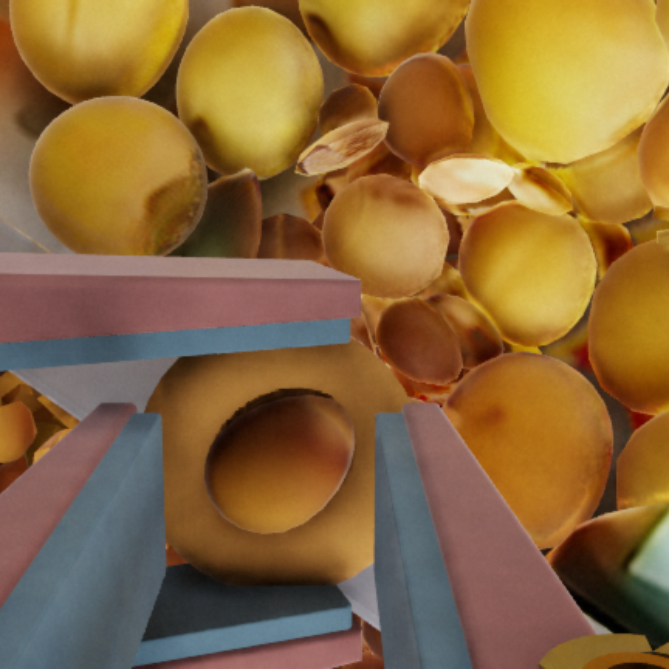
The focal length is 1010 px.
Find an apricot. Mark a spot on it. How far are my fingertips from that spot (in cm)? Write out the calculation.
Where the fingertips would meet: at (268, 497), depth ≈ 11.4 cm
Apricot: at (245, 79), depth ≈ 21.0 cm
Forward = object depth − fingertip depth = 21.0 − 11.4 = 9.6 cm
Right of the fingertips ≈ -1.0 cm
Down from the fingertips ≈ -7.2 cm
Distance = √(forward² + right² + down²) = √(9.6² + (-1.0)² + (-7.2)²) = 12.0 cm
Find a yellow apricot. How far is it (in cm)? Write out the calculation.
Location: (109, 180)
Edges: (29, 176), (207, 176)
Size in pixels = 207 − 29 = 178 px
Actual size ≈ 3.7 cm
Depth = focal length × actual size / size in pixels = 1010 × 3.7 / 178 = 21.0 cm
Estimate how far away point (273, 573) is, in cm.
12.9
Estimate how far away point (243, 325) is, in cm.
11.2
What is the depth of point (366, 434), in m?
0.126
